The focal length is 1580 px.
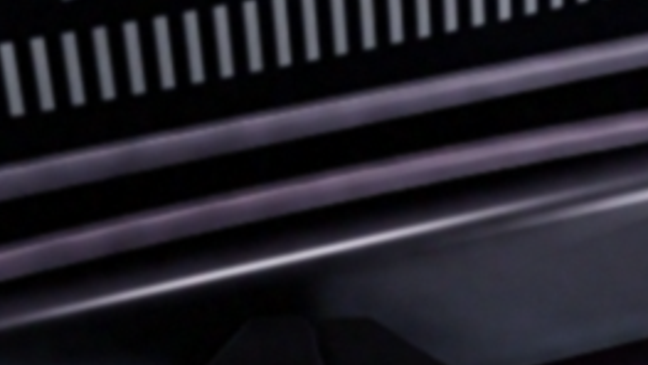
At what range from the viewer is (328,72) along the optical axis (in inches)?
4.19

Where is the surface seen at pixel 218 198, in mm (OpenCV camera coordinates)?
(-7, 1, 107)

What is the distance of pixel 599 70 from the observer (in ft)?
0.373

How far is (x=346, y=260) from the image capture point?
11.3 cm

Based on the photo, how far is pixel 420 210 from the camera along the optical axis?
11.5 cm

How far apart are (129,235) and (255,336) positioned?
0.011 m

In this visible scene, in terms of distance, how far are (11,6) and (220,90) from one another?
1.5 centimetres

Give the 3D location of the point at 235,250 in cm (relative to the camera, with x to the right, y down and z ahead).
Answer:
(-0.6, 0.5, 11.1)

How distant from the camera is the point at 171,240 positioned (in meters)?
0.111

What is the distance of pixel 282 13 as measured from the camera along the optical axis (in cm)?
10.4

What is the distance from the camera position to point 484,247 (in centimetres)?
11.6

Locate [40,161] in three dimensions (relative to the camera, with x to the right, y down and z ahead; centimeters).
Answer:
(-1.8, -0.1, 10.1)

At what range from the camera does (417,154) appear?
0.111 meters

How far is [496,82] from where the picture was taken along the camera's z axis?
0.110 meters
